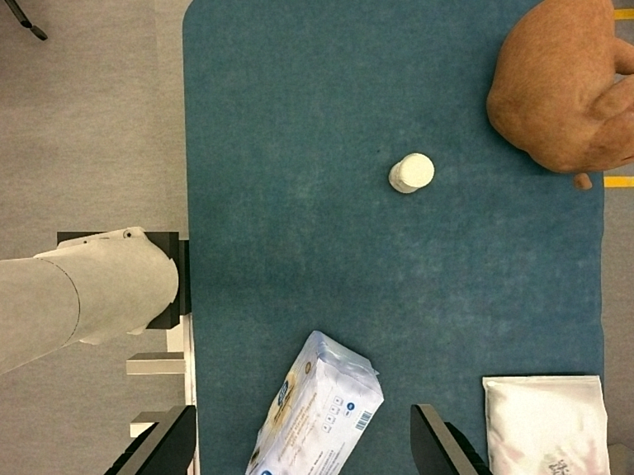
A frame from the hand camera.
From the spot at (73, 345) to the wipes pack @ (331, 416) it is 166.4 cm.
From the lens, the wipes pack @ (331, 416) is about 29.2 cm away.
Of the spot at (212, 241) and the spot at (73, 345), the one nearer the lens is the spot at (212, 241).
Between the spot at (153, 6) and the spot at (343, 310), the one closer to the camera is the spot at (343, 310).
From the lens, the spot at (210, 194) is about 39.3 cm away.
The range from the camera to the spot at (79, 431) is 120.2 cm.
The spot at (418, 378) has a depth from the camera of 38.5 cm.
